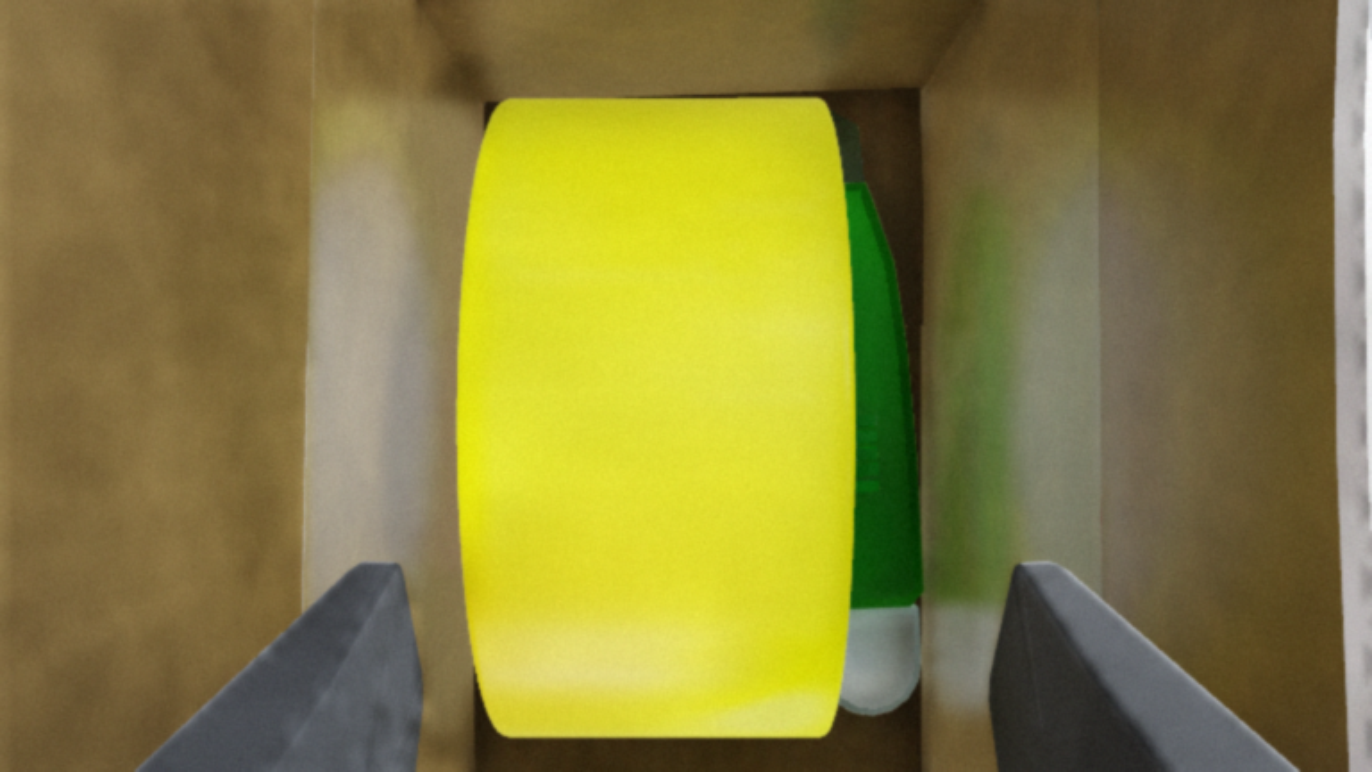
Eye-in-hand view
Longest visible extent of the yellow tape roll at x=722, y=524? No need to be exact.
about 8 cm
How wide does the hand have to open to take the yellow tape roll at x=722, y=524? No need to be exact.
about 5 cm
